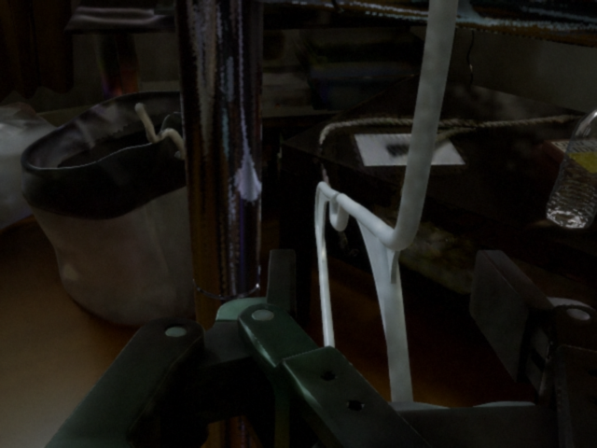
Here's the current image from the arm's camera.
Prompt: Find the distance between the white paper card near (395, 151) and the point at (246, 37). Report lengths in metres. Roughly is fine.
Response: Roughly 0.85 m.

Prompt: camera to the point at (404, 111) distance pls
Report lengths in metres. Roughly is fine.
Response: Roughly 1.15 m.

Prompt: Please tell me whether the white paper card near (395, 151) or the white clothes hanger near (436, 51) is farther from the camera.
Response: The white paper card.

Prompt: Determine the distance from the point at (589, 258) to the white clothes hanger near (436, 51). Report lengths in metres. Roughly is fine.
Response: Roughly 0.73 m.

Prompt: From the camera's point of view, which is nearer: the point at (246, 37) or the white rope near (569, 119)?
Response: The point at (246, 37).

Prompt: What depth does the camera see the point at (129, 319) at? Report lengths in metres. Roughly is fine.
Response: Roughly 1.21 m.

